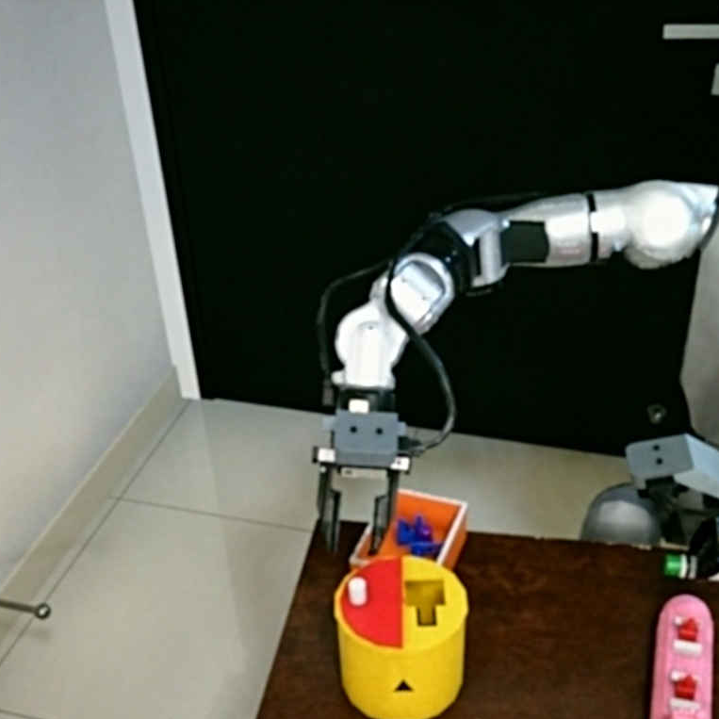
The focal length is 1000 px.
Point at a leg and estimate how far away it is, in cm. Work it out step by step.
Position in the image: (672, 715)
Edge pixels: (653, 679), (711, 683)
Size in the image = √((711 − 653)² + (683 − 679)²) = 58 px
Real size ≈ 5.1 cm
Depth = focal length × real size ÷ size in the image = 1000 × 5.1 ÷ 58 = 87.9 cm
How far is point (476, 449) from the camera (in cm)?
241.6
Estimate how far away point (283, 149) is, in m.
2.109
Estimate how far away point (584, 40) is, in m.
1.820
